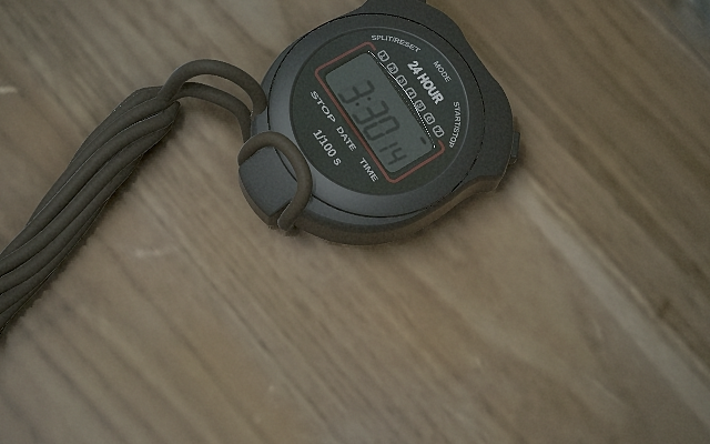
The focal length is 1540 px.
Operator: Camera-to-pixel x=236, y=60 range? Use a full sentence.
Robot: The distance between the camera and pixel x=236, y=60 comes out to 413 mm.
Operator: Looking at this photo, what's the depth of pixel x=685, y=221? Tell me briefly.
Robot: From the lens, pixel x=685, y=221 is about 411 mm away.
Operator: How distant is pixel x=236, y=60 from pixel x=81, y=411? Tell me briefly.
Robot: The distance separating pixel x=81, y=411 and pixel x=236, y=60 is roughly 102 mm.
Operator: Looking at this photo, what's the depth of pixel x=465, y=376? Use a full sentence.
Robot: In this image, the depth of pixel x=465, y=376 is roughly 393 mm.
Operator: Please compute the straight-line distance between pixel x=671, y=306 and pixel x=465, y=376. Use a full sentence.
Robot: A string stretched from pixel x=671, y=306 to pixel x=465, y=376 would measure 58 mm.
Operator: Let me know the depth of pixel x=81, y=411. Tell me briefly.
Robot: The depth at pixel x=81, y=411 is 382 mm.
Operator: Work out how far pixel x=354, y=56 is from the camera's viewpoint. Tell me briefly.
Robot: The camera is separated from pixel x=354, y=56 by 396 mm.
